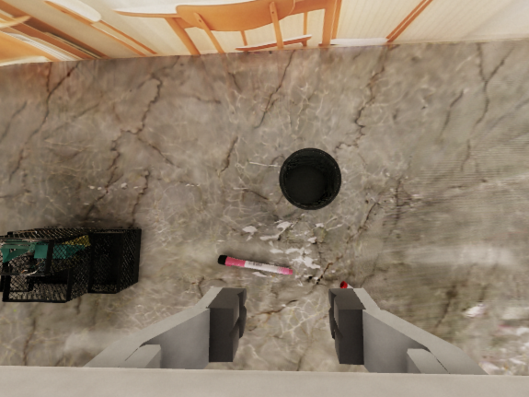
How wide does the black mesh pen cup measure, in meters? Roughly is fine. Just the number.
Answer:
0.09
